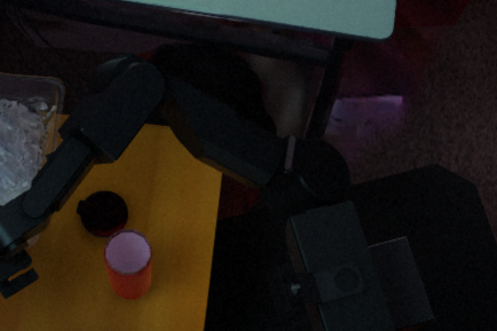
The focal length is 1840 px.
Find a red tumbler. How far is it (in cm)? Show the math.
Location: (124, 249)
Edges: (105, 264), (150, 264)
Span in pixels = 150 − 105 = 45 px
Physical span ≈ 7.6 cm
Depth = focal length × physical span ÷ span in pixels = 1840 × 7.6 ÷ 45 = 310.8 cm
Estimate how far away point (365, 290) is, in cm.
301.5
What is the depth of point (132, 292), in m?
3.177
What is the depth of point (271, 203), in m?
3.131
